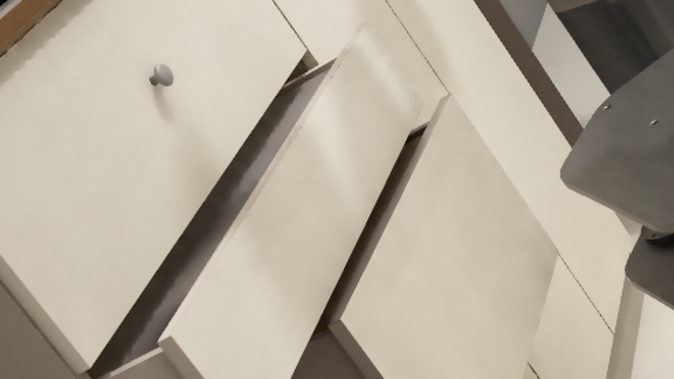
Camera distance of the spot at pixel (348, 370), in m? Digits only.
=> 1.44
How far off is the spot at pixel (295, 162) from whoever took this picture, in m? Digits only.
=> 1.50
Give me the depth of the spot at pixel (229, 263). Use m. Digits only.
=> 1.33
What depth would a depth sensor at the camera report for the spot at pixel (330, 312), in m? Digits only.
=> 1.49
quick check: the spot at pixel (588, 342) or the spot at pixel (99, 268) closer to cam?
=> spot at pixel (99, 268)
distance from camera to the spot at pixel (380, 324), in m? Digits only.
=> 1.45
